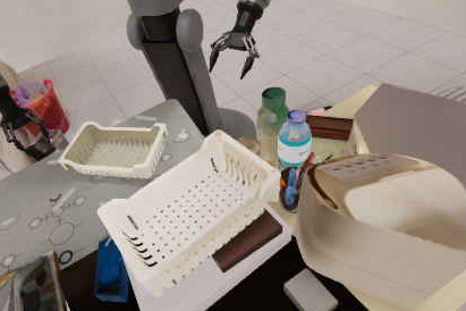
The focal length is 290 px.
The true length of the white basket at pixel <184, 225>, not its pixel size, is 0.297 m.
The dark brown rectangular block at pixel <270, 226> appears at a camera distance of 0.594 m.
The longest visible dimension of the white plastic slotted basket at pixel <159, 129> is 0.302 m.
From the viewpoint of this photo, the white plastic slotted basket at pixel <159, 129> is 0.922 m away.
